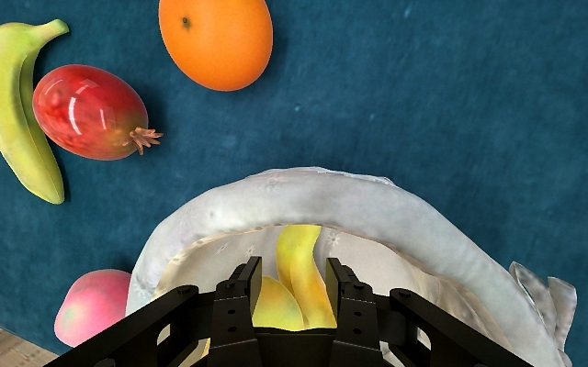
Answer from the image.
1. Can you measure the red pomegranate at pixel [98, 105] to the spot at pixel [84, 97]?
About 1 cm.
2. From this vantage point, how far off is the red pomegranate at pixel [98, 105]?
It's about 17 cm away.
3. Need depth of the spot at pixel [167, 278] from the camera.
Looks like 11 cm.
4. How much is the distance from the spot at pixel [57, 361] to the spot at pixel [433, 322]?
Around 11 cm, point to point.
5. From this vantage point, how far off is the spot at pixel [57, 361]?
Around 6 cm.
